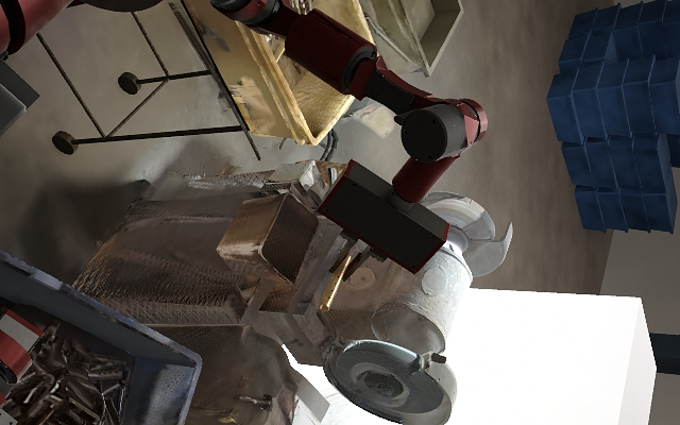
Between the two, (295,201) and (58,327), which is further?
(295,201)

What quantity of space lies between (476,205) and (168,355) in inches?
31.96

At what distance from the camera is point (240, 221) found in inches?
65.89

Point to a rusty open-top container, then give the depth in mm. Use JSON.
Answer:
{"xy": [279, 231], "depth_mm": 1730}

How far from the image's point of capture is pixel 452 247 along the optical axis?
1.626m

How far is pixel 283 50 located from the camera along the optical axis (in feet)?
5.339

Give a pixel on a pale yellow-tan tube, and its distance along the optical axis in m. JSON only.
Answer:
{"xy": [325, 300], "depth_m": 1.012}

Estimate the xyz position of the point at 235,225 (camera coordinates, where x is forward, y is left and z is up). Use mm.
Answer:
(1674, 234, -30)

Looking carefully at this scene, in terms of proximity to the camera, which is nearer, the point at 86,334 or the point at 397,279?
the point at 86,334

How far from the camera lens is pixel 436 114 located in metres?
0.809

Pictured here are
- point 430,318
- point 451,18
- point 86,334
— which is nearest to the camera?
point 86,334

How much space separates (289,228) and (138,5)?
1176 millimetres

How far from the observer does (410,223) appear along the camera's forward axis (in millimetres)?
967

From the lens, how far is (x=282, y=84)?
55.27 inches

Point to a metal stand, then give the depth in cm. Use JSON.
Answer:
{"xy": [68, 145], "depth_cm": 187.7}

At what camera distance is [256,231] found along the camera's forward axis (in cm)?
161.6

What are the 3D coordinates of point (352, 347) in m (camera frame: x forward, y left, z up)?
(1.444, -0.024, -0.262)

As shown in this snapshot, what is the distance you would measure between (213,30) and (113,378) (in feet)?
2.186

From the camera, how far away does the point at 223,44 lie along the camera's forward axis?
1.425 m

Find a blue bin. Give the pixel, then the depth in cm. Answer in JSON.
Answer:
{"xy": [158, 363], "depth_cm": 116.9}
